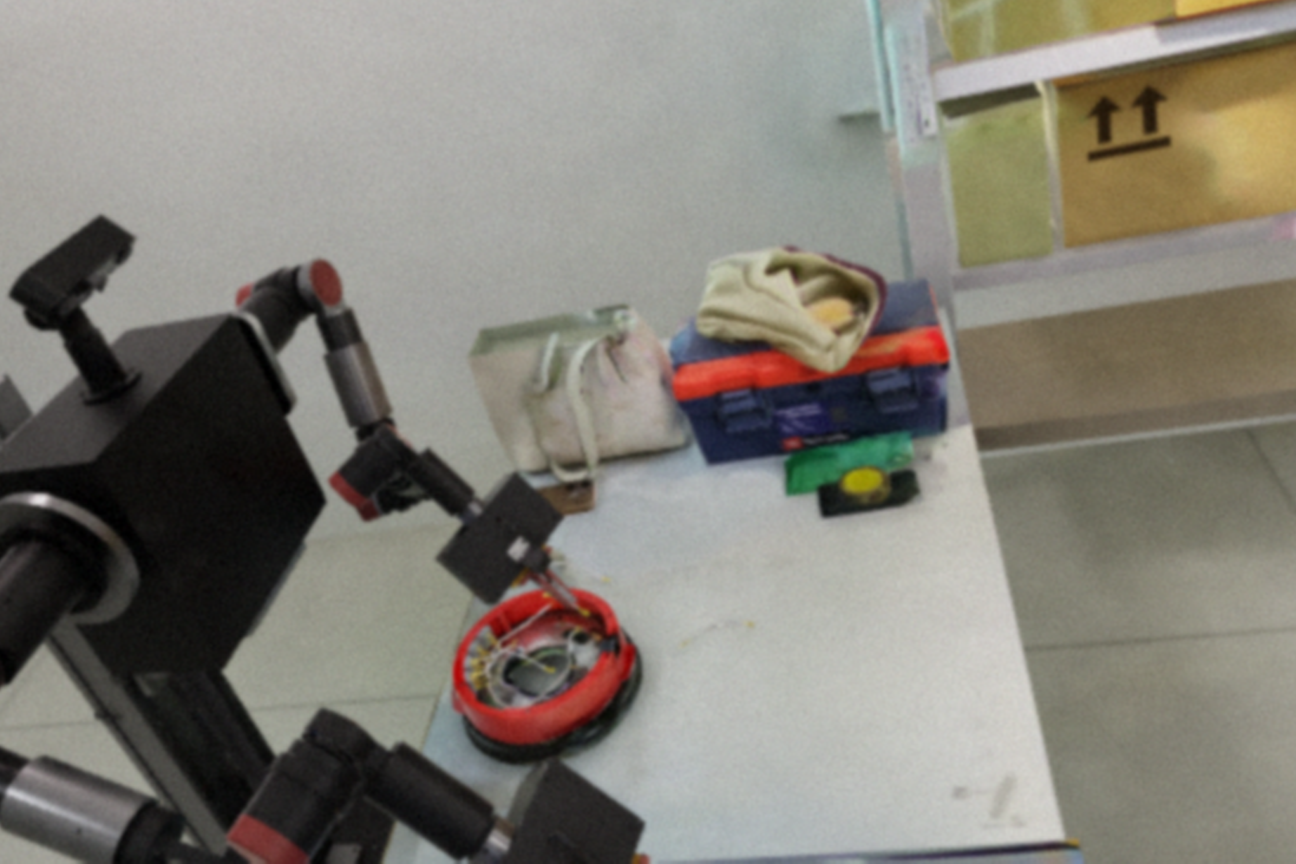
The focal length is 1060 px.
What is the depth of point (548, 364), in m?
1.645
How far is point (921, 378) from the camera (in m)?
1.528
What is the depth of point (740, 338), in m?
1.572
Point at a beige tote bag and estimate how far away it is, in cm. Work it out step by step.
Location: (539, 369)
Opposite edges: (555, 316), (601, 462)
Span in the image = √((601 − 555)² + (462 − 316)²) = 153 px
Actual span ≈ 25.3 cm
Depth = focal length × actual span ÷ span in the image = 1060 × 25.3 ÷ 153 = 175.3 cm
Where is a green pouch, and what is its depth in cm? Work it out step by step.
Location: (853, 454)
Opposite edges: (786, 477), (910, 444)
Span in the image = √((910 − 786)² + (477 − 444)²) = 128 px
Actual span ≈ 18.8 cm
Depth = focal length × actual span ÷ span in the image = 1060 × 18.8 ÷ 128 = 155.7 cm
